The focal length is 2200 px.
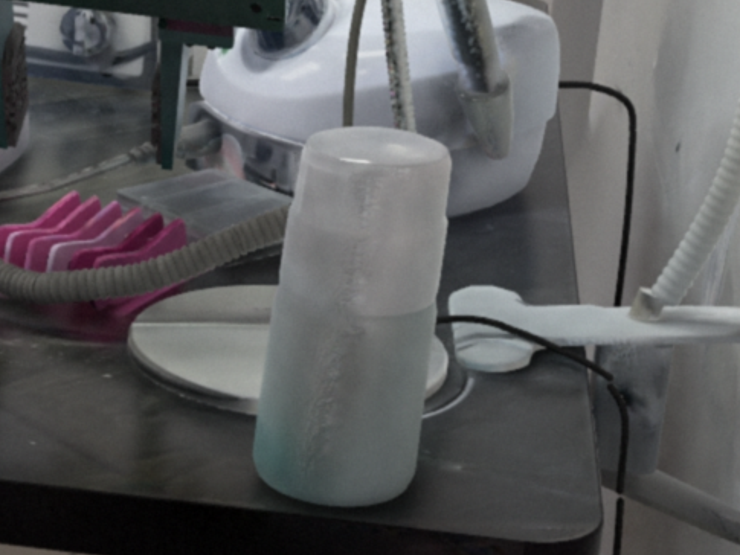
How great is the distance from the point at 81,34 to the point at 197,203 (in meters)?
0.187

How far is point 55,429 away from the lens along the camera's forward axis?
647 millimetres

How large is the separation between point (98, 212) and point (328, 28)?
123 millimetres

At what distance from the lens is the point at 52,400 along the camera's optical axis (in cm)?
66.6

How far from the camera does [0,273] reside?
740 millimetres

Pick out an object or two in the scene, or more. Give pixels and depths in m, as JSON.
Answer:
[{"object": "translucent bottle", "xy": [362, 378], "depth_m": 0.598}]

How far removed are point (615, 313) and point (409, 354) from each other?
16.9 cm

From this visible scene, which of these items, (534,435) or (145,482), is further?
(534,435)

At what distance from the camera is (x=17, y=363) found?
691 millimetres

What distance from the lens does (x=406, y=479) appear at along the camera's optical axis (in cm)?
62.1

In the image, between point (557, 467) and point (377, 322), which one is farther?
point (557, 467)

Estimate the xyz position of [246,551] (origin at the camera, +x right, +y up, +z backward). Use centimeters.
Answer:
(-3.4, -7.6, -61.3)

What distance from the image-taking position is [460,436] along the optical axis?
2.204 feet

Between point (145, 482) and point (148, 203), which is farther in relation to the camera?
point (148, 203)

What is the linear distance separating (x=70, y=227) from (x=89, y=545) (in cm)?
19.0

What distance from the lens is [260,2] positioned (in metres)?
0.743

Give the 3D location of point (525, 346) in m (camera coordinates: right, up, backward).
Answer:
(0.051, -0.023, -0.732)

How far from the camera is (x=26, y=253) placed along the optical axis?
742 mm
